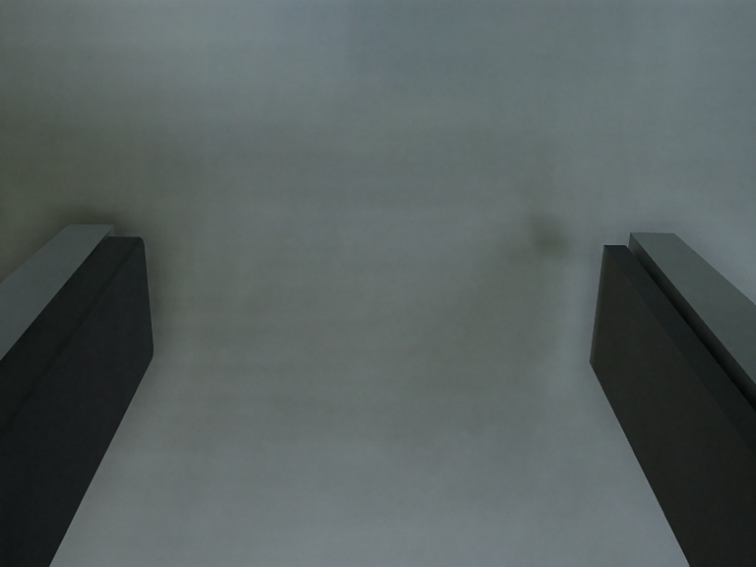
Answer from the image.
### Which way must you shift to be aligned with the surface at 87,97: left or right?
Confirmed: left.

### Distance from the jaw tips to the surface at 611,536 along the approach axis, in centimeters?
About 1.8cm along the axis.

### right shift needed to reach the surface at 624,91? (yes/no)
Yes

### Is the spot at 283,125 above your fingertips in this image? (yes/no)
Yes.

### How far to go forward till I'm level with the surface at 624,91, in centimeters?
That'd be 1.8cm.

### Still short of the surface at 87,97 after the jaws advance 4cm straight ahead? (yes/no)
No

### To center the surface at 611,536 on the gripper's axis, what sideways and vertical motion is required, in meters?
The gripper should go 0.031m to the right and 0.042m down.

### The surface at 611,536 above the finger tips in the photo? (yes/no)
No.

